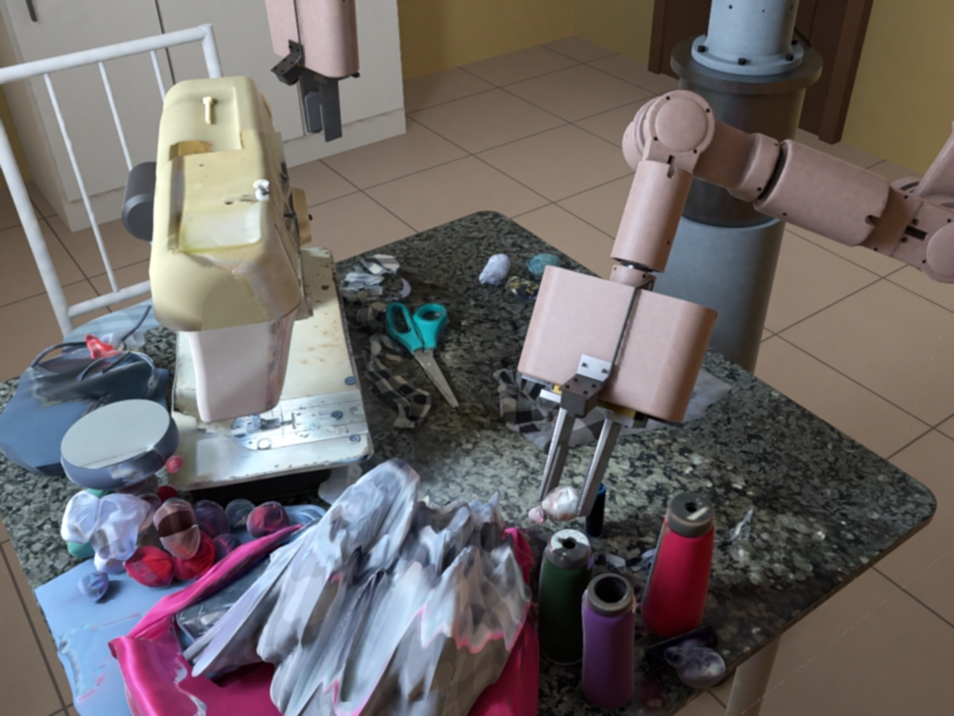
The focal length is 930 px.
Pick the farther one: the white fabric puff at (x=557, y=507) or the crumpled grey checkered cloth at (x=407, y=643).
white fabric puff
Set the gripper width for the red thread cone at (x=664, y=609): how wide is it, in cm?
4
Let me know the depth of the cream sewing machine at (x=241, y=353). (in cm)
76
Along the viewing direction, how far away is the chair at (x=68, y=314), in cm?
151
